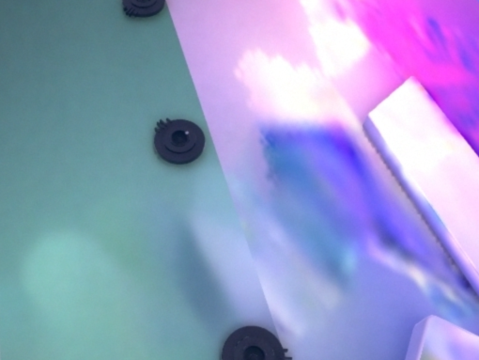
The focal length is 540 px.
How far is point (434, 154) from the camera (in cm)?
54.6
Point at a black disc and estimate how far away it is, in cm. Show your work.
Pixel: (244, 358)
Opposite edges: (221, 356), (286, 356)
Span in the image = 286 − 221 = 65 px
True span ≈ 5.5 cm
Depth = focal length × true span / span in the image = 540 × 5.5 / 65 = 45.7 cm
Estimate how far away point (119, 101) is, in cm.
60.8
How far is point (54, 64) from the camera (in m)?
0.64
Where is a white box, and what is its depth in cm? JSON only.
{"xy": [455, 188], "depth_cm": 52.7}
